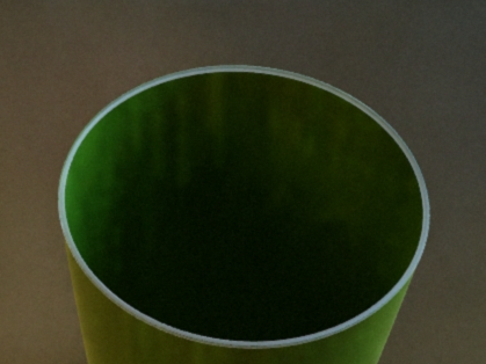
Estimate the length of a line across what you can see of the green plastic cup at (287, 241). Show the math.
Real size ≈ 7.8 cm
Edge pixels: (65, 241), (426, 241)
Size in the image = 426 - 65 = 361 px
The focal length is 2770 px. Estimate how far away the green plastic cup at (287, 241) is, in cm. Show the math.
Depth = focal length · real size / size in the image = 2770 · 7.8 / 361 = 59.9 cm
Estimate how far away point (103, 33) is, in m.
0.730
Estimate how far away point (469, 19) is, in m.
0.737
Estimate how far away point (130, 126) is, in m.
0.606
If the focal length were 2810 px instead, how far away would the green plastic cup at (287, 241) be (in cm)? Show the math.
Depth = focal length · real size / size in the image = 2810 · 7.8 / 361 = 60.7 cm
